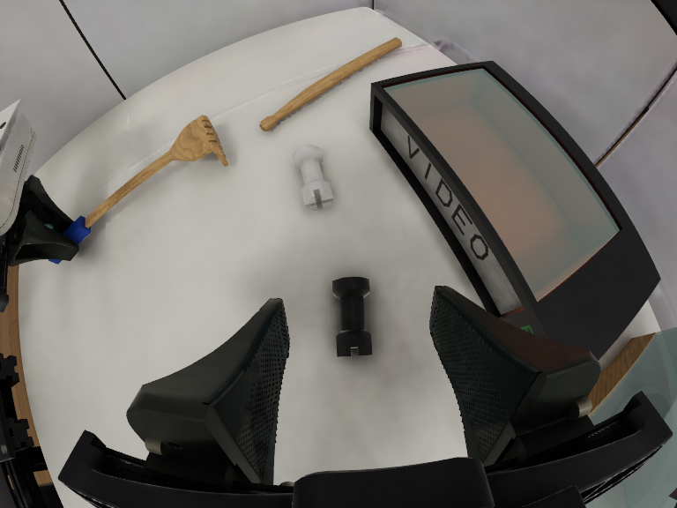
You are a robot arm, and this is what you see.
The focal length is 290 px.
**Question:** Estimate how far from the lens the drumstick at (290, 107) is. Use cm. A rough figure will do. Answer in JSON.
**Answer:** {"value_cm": 24}

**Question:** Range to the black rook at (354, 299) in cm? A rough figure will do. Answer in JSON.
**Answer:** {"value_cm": 17}

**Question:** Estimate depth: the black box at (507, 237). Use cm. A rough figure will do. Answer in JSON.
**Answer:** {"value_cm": 14}

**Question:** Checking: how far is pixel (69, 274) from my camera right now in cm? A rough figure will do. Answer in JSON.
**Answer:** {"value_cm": 21}

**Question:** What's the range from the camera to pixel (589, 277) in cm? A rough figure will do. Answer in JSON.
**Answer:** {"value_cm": 13}

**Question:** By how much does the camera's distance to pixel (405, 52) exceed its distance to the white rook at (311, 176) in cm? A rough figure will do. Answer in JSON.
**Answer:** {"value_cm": 8}

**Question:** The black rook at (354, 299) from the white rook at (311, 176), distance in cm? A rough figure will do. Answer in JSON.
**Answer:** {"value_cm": 9}

